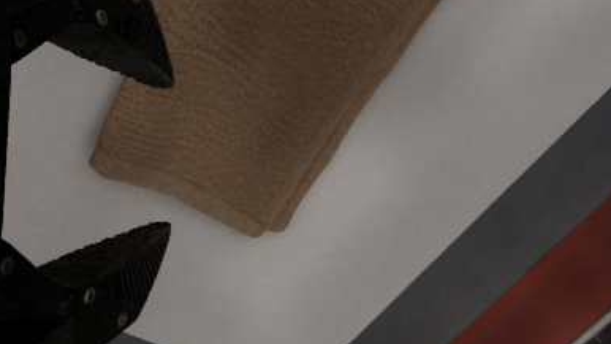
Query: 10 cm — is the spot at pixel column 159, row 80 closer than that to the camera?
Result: no
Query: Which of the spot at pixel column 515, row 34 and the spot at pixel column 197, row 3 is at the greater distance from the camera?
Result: spot at pixel column 515, row 34
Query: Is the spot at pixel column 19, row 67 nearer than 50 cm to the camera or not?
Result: yes
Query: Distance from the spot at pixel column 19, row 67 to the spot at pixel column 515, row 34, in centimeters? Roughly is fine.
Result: 37
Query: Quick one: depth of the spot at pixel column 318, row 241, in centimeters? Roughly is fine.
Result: 34
